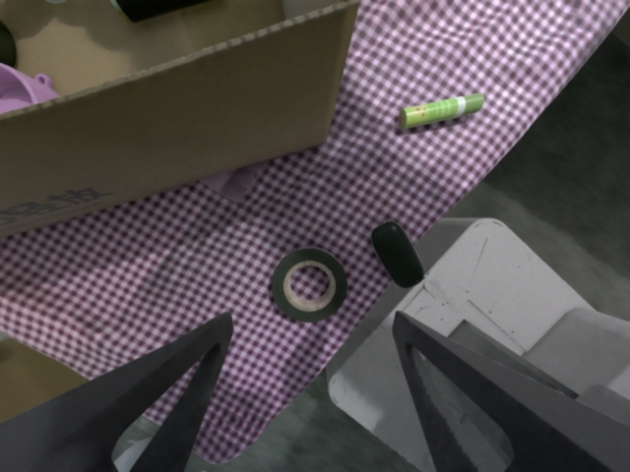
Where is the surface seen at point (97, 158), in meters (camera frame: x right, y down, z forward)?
(-0.102, -0.036, 0.091)

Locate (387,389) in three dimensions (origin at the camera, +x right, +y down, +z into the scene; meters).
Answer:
(0.150, 0.320, 0.406)

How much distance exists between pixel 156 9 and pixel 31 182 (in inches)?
5.78

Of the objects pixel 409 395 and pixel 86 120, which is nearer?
pixel 86 120

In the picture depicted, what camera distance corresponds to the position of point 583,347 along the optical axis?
35.0 centimetres

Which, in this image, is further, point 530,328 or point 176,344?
point 530,328

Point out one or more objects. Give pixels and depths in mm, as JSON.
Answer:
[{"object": "green tube", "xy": [472, 107], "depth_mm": 153}, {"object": "black tape roll", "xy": [305, 313], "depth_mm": 164}, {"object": "black case", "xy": [385, 234], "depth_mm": 160}]

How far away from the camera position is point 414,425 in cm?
41.5

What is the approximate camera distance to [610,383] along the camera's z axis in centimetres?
30.3

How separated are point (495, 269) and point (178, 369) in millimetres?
517

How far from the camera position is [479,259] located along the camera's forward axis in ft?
1.262

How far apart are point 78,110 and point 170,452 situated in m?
0.118

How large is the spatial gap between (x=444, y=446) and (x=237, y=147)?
0.567 ft

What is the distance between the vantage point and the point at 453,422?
74 millimetres

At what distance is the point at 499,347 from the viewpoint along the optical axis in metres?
0.320

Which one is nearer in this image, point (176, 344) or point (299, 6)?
point (176, 344)

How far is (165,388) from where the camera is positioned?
6.0cm

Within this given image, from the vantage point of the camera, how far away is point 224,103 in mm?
81
